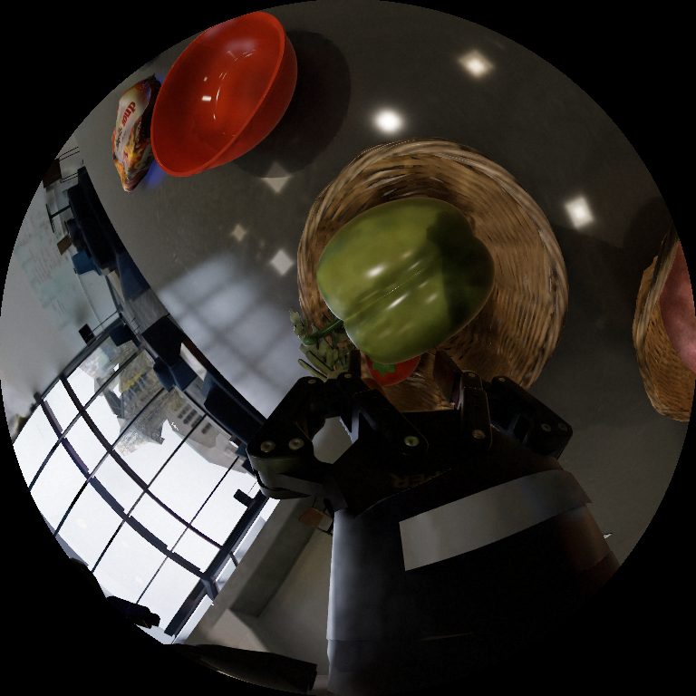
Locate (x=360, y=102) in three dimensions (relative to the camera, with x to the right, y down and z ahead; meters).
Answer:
(0.008, -0.159, 0.098)

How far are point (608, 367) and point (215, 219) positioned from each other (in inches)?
16.52

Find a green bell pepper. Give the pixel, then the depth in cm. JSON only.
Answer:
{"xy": [411, 253], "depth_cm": 8.5}

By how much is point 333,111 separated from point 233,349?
36.8 centimetres

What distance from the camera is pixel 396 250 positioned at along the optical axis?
0.09 metres

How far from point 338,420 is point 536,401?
12.16 inches

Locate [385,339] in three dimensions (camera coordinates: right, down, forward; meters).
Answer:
(0.016, -0.004, 0.103)

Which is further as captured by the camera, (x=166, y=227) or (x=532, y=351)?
(x=166, y=227)

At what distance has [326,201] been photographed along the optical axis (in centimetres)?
10.8

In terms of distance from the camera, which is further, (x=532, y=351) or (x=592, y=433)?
(x=592, y=433)

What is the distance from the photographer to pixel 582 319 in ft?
0.39

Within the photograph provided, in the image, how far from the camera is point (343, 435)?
1.310 feet

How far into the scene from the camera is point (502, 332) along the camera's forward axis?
143 mm

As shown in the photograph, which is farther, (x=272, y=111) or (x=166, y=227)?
(x=166, y=227)

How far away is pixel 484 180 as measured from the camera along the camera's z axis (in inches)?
2.91

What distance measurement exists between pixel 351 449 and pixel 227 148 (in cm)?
16.5

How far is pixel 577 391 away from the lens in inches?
5.98

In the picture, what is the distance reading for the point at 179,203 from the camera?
0.22 meters
